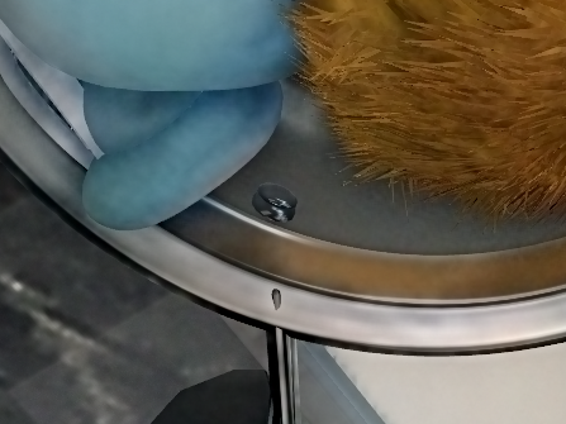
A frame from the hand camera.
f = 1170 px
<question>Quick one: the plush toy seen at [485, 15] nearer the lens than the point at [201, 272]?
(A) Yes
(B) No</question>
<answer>A</answer>
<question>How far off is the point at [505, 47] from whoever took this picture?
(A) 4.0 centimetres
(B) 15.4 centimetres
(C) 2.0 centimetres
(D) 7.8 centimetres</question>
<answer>D</answer>
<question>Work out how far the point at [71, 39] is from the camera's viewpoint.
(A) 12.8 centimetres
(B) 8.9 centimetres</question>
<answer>B</answer>
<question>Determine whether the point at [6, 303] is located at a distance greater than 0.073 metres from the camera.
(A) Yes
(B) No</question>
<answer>A</answer>
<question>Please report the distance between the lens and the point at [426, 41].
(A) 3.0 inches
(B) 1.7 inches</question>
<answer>A</answer>
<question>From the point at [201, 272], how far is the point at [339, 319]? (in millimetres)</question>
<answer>14 millimetres</answer>
